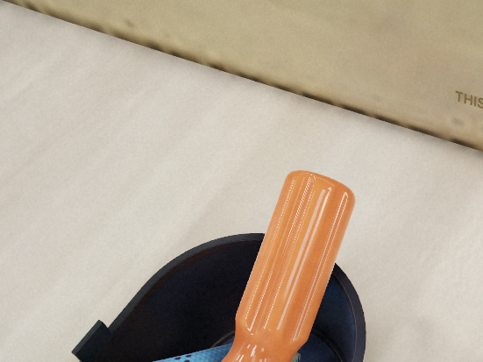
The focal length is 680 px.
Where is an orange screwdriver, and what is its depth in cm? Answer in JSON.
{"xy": [295, 243], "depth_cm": 24.1}
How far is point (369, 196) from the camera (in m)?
0.36
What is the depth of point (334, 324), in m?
0.29
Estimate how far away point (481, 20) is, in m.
0.30
